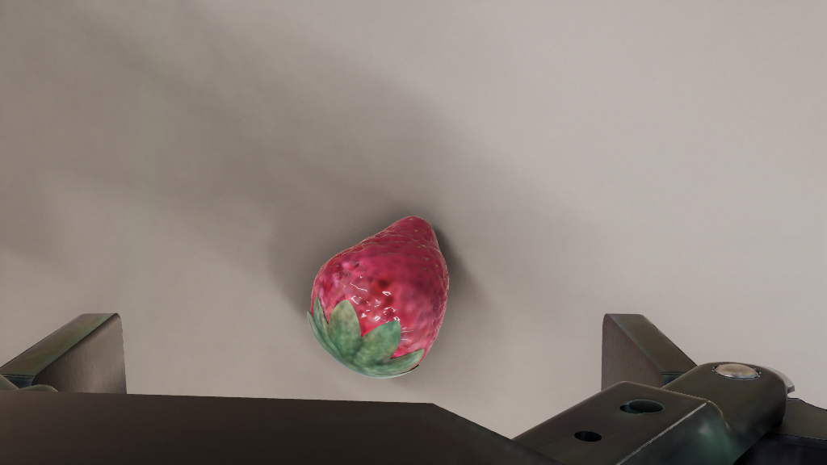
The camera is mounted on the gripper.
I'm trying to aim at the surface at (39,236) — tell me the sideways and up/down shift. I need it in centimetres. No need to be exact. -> left 8; up 2
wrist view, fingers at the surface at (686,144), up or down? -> up
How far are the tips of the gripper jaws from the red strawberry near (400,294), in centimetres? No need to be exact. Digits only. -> 2
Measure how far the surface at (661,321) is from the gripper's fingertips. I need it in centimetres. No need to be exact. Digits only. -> 8
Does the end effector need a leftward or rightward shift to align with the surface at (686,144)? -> right
